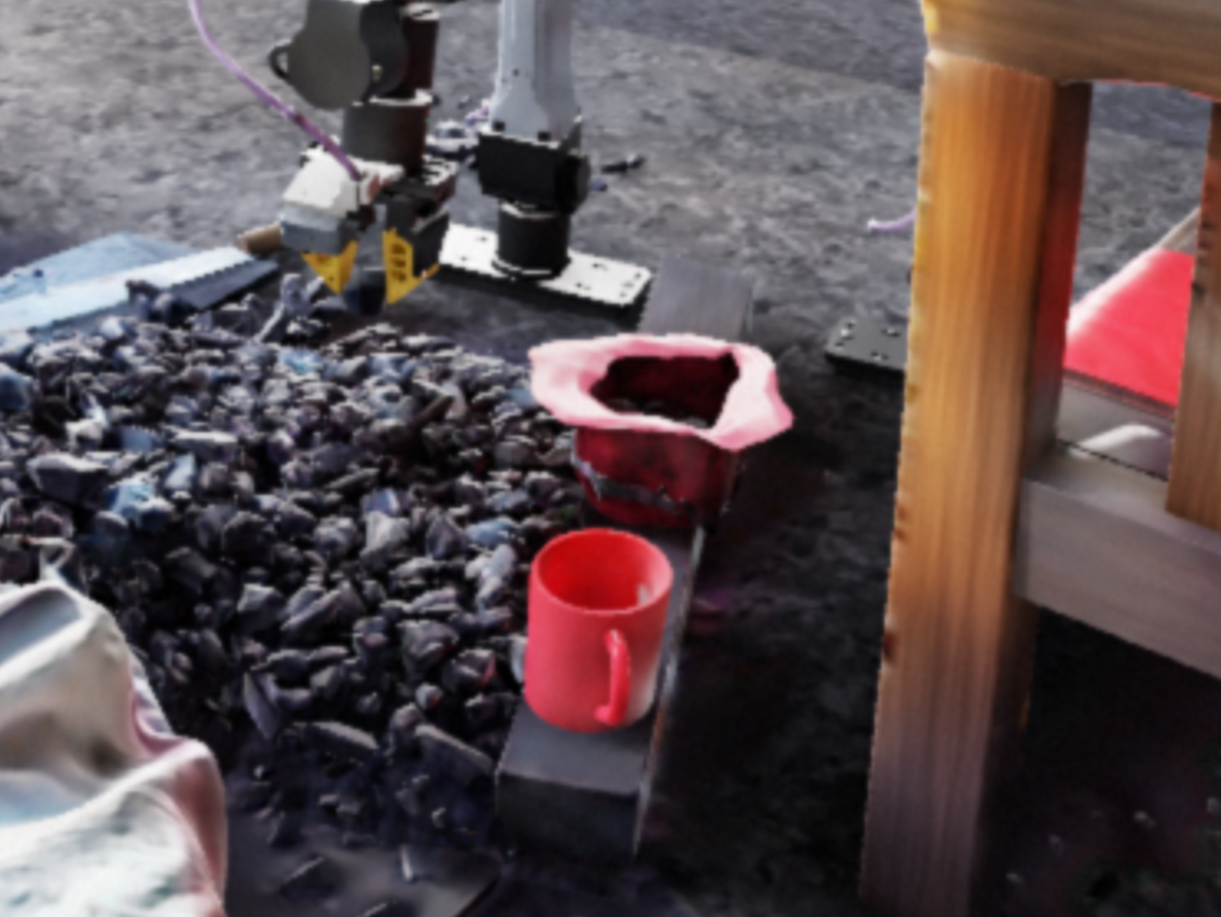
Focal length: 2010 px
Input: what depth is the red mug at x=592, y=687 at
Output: The camera is separated from the red mug at x=592, y=687 by 1.15 meters.
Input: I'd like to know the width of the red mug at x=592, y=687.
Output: Measured across, the red mug at x=592, y=687 comes to 0.08 meters.
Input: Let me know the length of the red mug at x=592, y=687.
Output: The longest side of the red mug at x=592, y=687 is approximately 0.12 meters.
